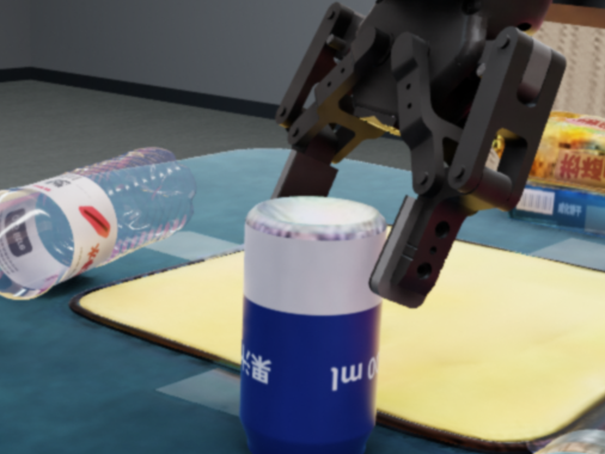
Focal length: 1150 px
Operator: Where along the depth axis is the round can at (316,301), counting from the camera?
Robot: 0.43m
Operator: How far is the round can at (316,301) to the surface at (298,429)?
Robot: 0.05m
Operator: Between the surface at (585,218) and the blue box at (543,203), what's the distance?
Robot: 0.03m
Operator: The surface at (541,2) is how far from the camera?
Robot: 0.43m
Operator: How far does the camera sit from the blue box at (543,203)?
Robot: 0.86m
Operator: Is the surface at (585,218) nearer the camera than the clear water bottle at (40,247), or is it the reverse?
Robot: the clear water bottle at (40,247)
